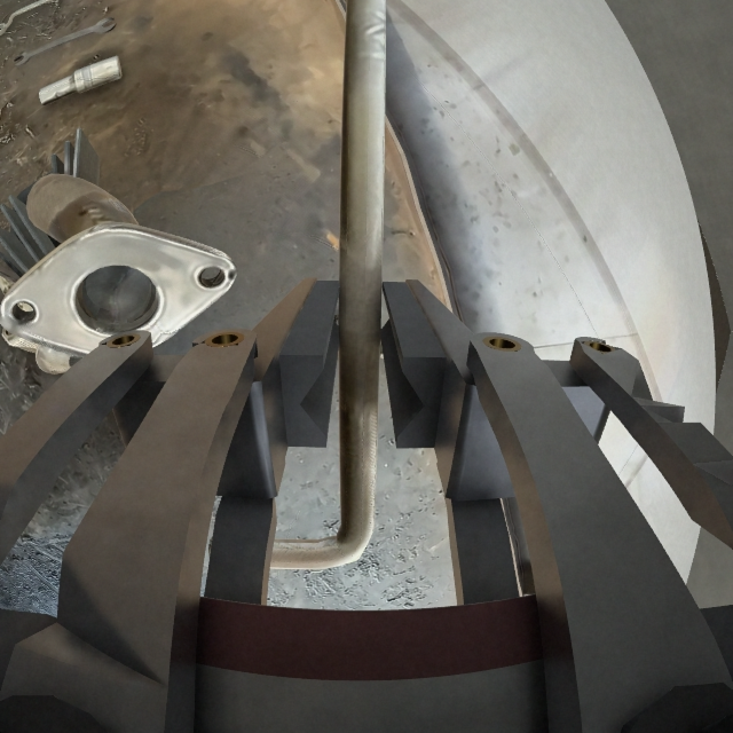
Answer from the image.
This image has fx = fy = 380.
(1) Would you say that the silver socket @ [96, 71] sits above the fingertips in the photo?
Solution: Yes.
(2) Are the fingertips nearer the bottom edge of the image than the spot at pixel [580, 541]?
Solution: No.
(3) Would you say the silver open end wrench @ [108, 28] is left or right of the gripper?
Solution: Going by the photo, left.
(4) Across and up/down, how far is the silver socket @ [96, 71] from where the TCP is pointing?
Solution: Move 218 mm to the left and 178 mm up to align with the silver socket @ [96, 71].
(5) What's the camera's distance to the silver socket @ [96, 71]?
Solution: The depth is 183 mm.
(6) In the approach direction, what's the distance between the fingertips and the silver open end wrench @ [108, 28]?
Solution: Approximately 193 mm.
